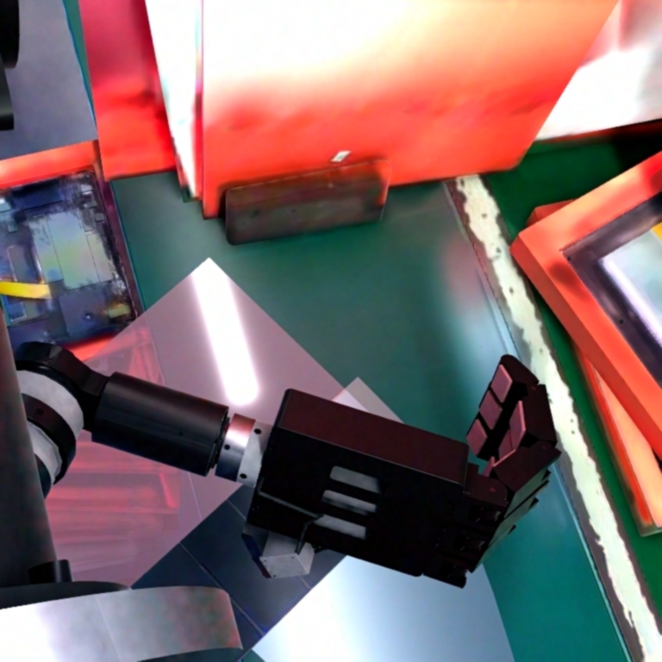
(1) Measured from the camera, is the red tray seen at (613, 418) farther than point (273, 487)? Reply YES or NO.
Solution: YES.
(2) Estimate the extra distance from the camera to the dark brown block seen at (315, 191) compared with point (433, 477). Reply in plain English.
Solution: I'd say 298 mm.
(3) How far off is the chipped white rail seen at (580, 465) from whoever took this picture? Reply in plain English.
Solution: The depth is 1021 mm.
